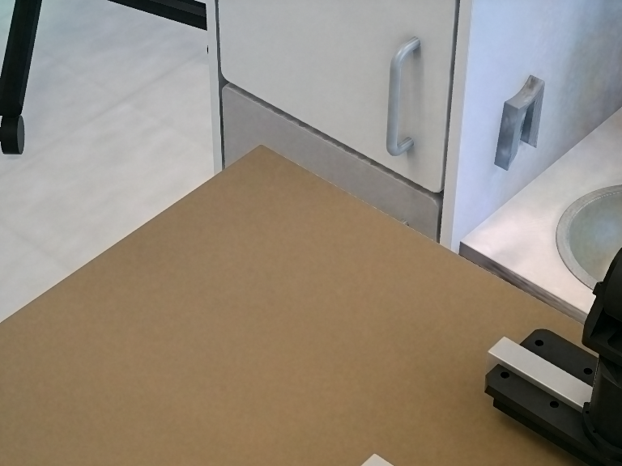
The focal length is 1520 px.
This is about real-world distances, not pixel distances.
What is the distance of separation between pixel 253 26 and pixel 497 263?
11.82 inches

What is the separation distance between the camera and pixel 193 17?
231.6 centimetres

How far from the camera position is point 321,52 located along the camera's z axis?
4.268ft

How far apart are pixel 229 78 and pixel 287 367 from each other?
1.345 feet

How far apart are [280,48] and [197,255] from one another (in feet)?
0.82

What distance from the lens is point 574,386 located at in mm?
1007

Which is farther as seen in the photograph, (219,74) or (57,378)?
(219,74)

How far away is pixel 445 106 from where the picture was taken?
1.23 m

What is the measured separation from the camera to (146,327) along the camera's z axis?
1112mm

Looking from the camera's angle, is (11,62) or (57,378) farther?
(11,62)

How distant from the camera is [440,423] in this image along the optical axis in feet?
3.43

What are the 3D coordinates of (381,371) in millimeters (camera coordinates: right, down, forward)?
(50, 99, 1081)

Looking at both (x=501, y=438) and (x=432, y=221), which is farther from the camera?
(x=432, y=221)

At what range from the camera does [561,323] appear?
111.8 cm

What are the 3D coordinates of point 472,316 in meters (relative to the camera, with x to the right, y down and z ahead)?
(0.120, 0.062, 1.122)

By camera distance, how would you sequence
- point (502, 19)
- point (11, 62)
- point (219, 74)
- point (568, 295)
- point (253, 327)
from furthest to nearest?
1. point (11, 62)
2. point (219, 74)
3. point (568, 295)
4. point (502, 19)
5. point (253, 327)

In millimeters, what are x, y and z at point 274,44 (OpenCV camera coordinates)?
(-32, -166, 1339)

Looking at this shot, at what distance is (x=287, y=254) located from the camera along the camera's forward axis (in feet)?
3.85

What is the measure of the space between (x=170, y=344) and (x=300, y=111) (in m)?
0.34

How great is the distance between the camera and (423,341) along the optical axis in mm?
1103

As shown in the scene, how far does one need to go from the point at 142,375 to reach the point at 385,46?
0.35 meters

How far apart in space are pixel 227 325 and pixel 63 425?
0.15m

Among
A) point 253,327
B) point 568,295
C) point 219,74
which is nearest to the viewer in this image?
point 253,327
